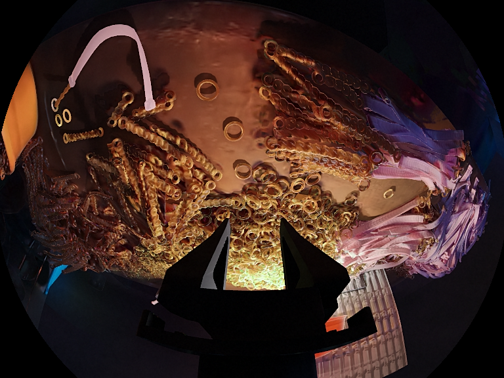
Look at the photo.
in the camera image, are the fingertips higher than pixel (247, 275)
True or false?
True.
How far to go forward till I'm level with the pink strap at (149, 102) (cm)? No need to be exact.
10 centimetres.
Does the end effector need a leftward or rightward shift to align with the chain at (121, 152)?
Left.
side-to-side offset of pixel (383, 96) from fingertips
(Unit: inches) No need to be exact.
7 inches to the right.
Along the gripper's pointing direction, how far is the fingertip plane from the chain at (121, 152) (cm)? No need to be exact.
11 centimetres.
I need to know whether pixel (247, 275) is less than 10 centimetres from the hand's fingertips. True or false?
False.
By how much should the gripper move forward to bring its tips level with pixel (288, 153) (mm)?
104 millimetres.
